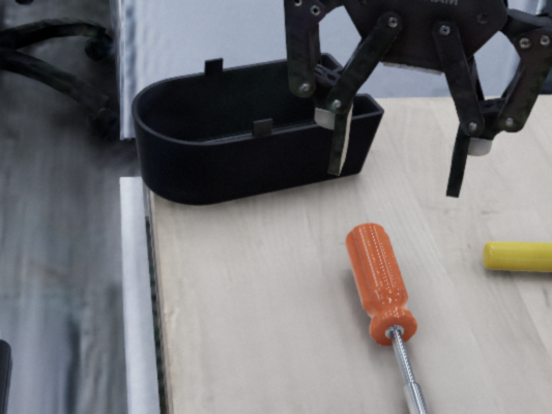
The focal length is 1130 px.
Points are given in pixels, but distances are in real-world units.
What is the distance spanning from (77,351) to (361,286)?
1.26 meters

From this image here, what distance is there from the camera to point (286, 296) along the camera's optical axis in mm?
737

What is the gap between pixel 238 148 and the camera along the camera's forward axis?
0.78 metres

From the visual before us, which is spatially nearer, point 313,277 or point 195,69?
point 313,277

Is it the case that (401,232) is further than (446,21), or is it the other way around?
(401,232)

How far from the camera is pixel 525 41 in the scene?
563 mm

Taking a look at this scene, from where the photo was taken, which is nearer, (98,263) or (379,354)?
(379,354)

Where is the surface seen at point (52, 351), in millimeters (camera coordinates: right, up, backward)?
(-376, -243, -1894)

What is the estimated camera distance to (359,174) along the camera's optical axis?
0.86 metres

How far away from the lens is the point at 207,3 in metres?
2.14

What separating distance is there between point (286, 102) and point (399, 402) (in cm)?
30.3

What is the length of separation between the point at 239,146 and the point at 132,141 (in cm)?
167.2

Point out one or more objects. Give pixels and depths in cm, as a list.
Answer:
- orange screwdriver (382, 297): 70.1 cm

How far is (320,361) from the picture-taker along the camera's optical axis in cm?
69.0

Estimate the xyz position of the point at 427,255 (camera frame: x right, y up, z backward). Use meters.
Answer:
(0.104, -0.033, -0.781)

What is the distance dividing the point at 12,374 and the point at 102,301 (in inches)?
8.86

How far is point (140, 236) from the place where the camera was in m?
0.86

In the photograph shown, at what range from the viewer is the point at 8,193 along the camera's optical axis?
88.45 inches
